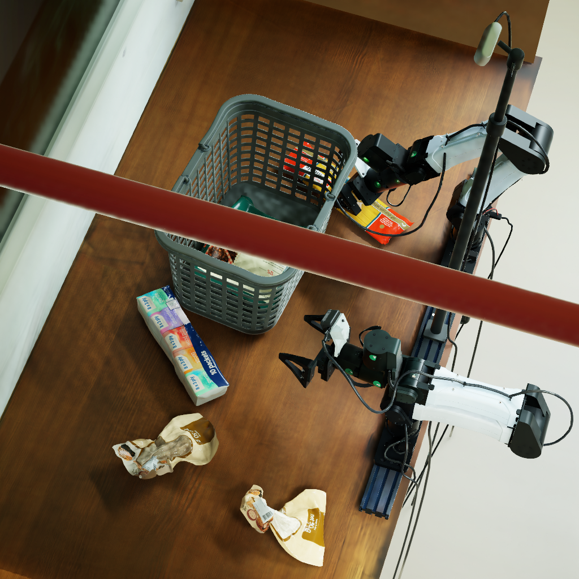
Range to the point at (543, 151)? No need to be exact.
4.0 m
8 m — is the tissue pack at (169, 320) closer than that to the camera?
yes
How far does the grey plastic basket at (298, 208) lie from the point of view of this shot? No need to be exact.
4.4 m
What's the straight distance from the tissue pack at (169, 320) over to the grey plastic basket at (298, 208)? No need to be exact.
0.4 m
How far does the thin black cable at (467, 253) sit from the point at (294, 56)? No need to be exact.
0.9 m
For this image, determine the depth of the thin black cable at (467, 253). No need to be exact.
4.0 m
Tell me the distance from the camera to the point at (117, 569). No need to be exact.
3.9 m
